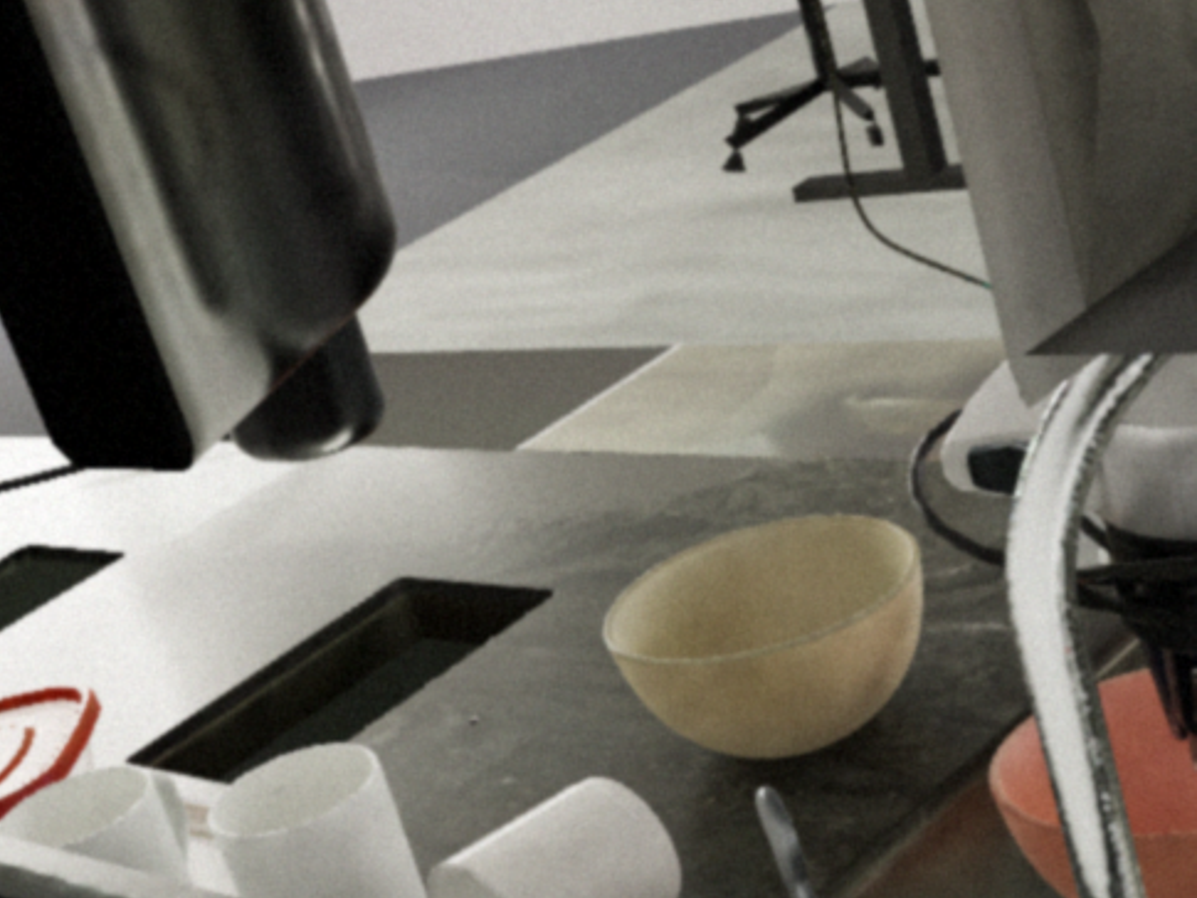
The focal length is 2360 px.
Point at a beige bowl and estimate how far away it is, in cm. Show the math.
Position in the image: (724, 610)
Edge pixels: (622, 670), (922, 610)
Size in pixels = sqrt((922 - 622)**2 + (670 - 610)**2) = 306 px
Physical size ~ 13.7 cm
Distance = focal length * physical size / size in pixels = 2360 * 13.7 / 306 = 105.7 cm
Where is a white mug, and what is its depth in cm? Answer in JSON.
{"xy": [559, 874], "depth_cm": 94.8}
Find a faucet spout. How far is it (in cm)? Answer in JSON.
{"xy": [1047, 469], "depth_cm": 60.7}
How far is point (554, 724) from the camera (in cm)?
121.5
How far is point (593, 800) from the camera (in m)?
0.976
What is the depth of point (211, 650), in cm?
147.6
